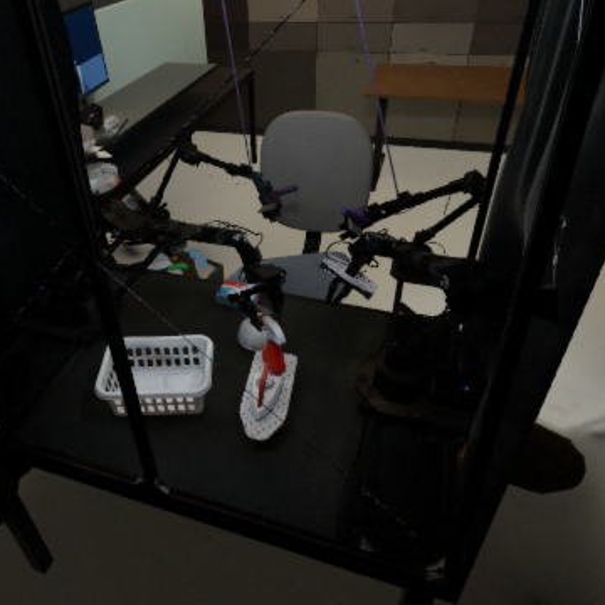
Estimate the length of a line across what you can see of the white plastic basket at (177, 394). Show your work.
True span ≈ 20.1 cm
Opposite edges: (168, 336), (172, 414)
Apparent span = √((172 − 168)² + (414 − 336)²) = 78 px
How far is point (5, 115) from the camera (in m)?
1.369
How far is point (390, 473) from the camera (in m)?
1.121
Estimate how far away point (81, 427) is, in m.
1.268
